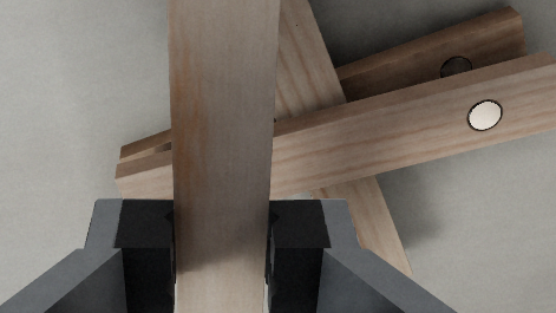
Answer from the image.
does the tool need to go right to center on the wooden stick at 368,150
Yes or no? yes
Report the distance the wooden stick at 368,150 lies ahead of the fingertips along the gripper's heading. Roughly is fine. Estimated 3cm.
